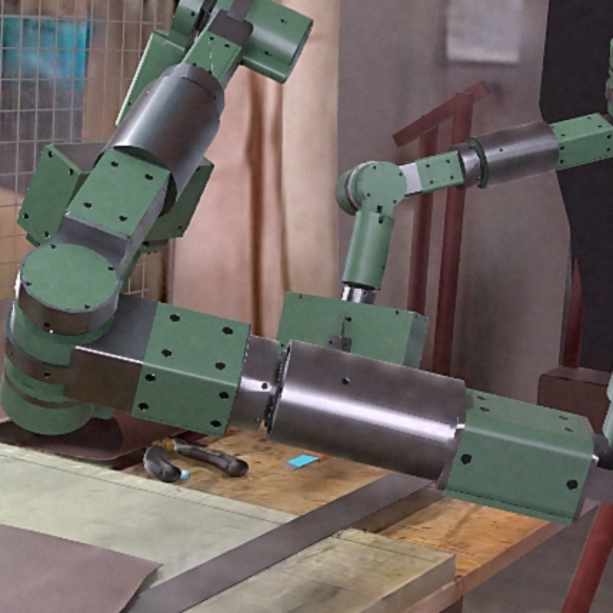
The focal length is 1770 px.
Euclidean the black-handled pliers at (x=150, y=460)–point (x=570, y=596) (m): 1.50
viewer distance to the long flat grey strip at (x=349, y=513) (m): 1.70
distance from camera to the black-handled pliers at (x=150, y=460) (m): 1.84
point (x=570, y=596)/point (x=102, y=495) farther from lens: point (x=570, y=596)
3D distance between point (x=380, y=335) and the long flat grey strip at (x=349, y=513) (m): 0.24
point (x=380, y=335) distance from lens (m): 1.87
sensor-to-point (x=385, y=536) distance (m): 1.65
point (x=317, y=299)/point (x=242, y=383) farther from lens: point (x=317, y=299)
